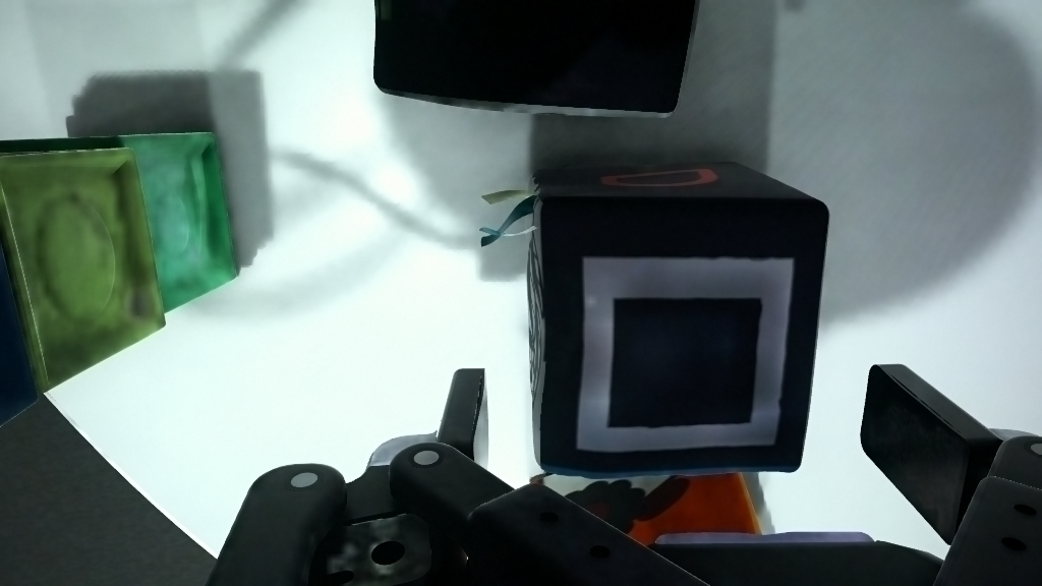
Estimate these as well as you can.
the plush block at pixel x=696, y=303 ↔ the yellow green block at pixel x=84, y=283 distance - 15.6 cm
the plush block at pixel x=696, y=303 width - 7.8 cm
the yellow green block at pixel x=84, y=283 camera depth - 17.7 cm
